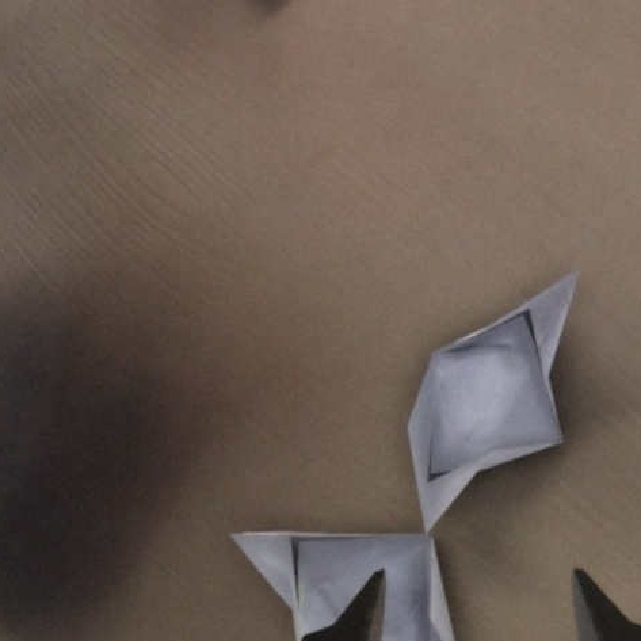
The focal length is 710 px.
**Given the point at [0, 245] and the point at [457, 445], return the one farther from the camera.**
point at [0, 245]

**The point at [419, 221] is how far from the camera? [inches]**
10.3

**How far does the camera sit from the point at [404, 548]? [inches]**
9.3

